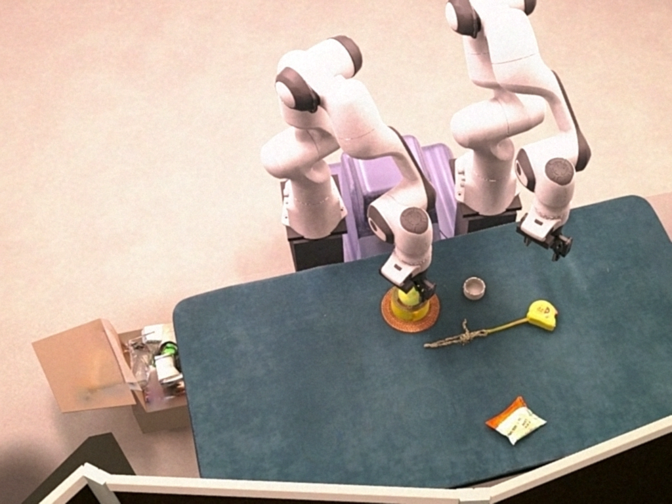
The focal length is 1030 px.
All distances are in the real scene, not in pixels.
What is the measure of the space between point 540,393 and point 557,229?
42.5 centimetres

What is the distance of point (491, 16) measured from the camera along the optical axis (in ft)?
7.83

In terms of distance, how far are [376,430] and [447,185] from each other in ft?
3.62

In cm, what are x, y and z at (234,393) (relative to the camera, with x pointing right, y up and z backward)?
(-26.0, -36.3, -263.9)

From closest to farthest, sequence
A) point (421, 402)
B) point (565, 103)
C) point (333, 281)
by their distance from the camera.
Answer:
point (565, 103), point (421, 402), point (333, 281)

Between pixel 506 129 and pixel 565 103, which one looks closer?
pixel 565 103

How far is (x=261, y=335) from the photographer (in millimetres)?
2731

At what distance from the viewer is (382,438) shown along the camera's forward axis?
255.3 cm

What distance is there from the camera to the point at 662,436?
1.53 metres

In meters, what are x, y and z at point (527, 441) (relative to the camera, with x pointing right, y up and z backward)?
(0.473, -0.467, -2.533)

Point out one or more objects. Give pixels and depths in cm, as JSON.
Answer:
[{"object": "woven coaster", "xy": [427, 321], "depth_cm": 272.7}, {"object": "yellow tape measure", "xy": [546, 320], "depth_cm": 267.8}]

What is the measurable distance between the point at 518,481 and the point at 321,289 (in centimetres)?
140.6

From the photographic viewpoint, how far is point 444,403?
2.60 meters

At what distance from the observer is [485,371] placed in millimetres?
2643

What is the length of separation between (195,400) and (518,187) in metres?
1.09

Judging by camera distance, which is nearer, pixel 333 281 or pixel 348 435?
pixel 348 435

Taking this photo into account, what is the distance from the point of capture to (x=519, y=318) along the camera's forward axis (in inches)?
107.29

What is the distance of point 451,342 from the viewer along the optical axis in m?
2.69
